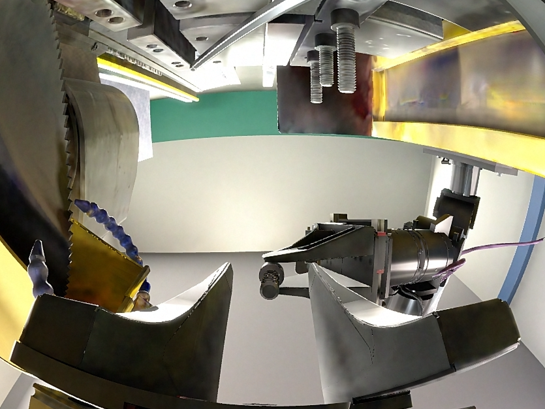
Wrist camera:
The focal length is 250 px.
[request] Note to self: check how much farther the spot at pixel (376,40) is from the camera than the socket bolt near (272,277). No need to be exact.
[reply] 5 cm behind.
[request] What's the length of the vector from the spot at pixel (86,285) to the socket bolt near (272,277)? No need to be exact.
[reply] It's about 24 cm.
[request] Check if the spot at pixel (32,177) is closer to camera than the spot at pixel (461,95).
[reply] yes
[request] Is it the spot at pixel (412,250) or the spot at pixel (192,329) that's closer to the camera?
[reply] That would be the spot at pixel (192,329).
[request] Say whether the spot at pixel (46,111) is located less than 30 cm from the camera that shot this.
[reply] yes
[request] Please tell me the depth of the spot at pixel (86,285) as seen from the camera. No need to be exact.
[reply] 23 cm or so.
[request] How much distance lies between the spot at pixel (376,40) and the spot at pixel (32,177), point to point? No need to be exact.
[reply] Just about 31 cm.
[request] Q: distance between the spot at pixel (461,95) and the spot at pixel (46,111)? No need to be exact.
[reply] About 45 cm, straight-line.
